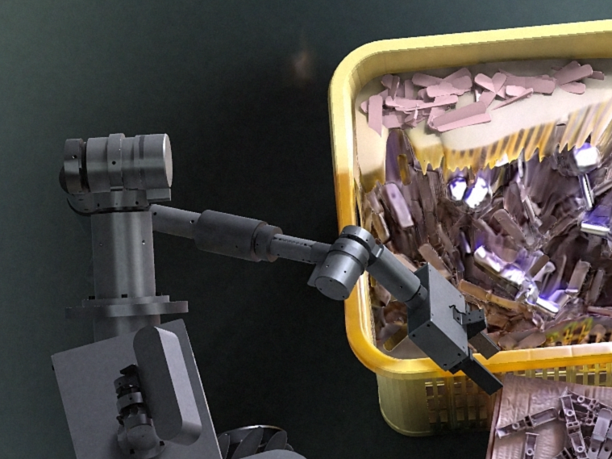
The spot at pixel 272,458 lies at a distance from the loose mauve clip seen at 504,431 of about 0.37 metres.
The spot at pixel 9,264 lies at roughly 5.30 metres from the camera.
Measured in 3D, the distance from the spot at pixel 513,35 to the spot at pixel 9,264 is 0.98 metres.
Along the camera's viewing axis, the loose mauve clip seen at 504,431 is 4.74 metres out.
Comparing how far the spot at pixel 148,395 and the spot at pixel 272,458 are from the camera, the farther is the spot at pixel 272,458.
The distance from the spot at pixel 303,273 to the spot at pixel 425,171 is 0.44 metres.
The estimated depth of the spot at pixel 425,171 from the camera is 4.90 metres.
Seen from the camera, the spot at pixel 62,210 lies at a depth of 5.33 metres.
